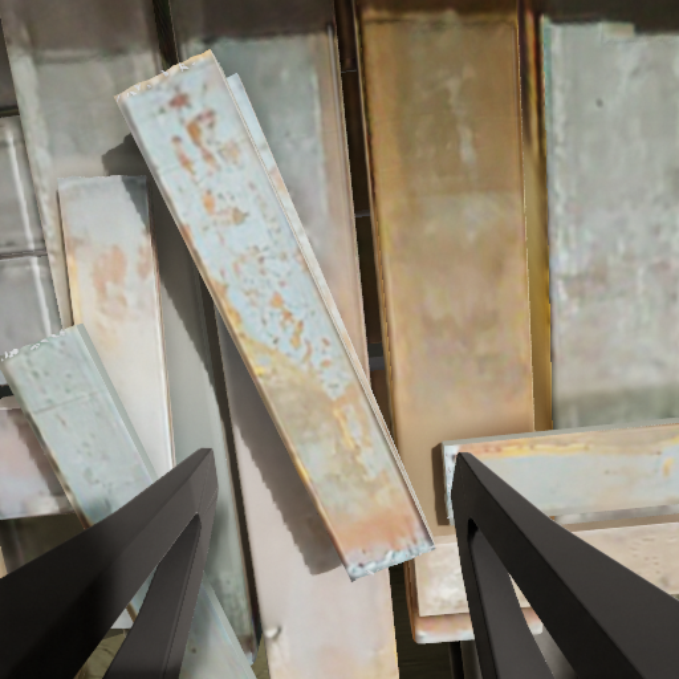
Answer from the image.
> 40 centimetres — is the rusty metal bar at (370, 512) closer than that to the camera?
yes
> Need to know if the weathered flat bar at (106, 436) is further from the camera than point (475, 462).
yes
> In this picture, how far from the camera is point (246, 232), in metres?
Estimated at 0.196 metres.
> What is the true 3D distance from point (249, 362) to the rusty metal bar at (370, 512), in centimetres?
Roughly 8.7 centimetres in a straight line.
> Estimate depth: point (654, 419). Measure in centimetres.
Maybe 23.5 centimetres.
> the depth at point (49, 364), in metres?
0.221 metres, roughly.
